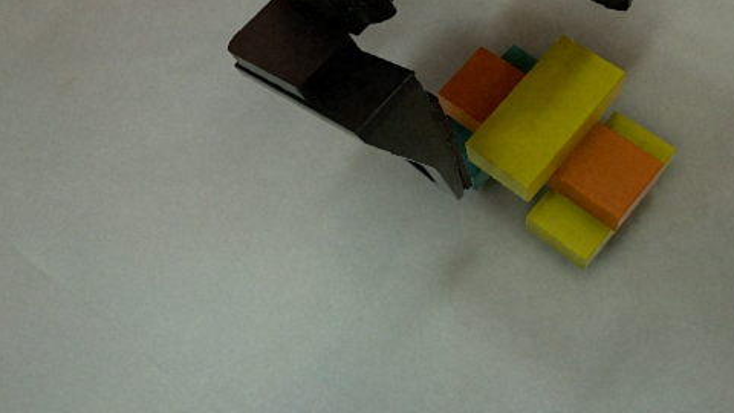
<question>What's the z-distance of the yellow block @ (566, 115) from the camera? Reply in plain English.</question>
<answer>I'd say 24.5 cm.</answer>
<question>Tell me the width of the yellow block @ (566, 115) in the real world. Reply in plain English.</question>
<answer>3.1 cm wide.</answer>
<question>How much does the yellow block @ (566, 115) measure along its longest side? Reply in plain English.</question>
<answer>Probably 6.1 cm.</answer>
<question>Can you measure the orange block @ (609, 181) to the yellow block @ (566, 115)? Reply in plain English.</question>
<answer>I get 2.9 cm.</answer>
